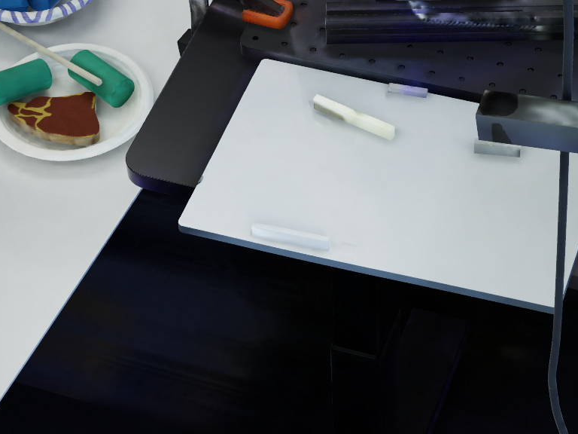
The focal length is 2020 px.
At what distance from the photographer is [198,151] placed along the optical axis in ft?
5.285

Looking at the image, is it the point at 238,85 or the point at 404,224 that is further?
the point at 238,85

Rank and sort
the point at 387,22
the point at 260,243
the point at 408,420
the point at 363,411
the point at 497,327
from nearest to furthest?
the point at 260,243 < the point at 387,22 < the point at 363,411 < the point at 408,420 < the point at 497,327

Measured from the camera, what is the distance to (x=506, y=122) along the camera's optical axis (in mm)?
1050

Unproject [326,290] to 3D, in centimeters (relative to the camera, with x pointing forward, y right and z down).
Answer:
(268.2, 5.0, 9.8)

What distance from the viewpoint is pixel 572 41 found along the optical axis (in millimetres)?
1022

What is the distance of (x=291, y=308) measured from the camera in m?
2.664

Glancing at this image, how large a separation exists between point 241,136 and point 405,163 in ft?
0.441

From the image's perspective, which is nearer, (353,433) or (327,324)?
(353,433)

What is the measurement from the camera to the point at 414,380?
247.2cm

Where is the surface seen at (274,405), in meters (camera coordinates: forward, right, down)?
(2.558, -0.019, 0.239)

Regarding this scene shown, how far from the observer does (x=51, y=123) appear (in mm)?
1825

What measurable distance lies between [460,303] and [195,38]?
40.77 inches

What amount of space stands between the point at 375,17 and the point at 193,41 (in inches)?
6.28

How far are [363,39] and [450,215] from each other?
0.200 m

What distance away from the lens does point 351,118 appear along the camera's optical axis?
160.9 centimetres

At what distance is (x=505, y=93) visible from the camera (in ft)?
3.478
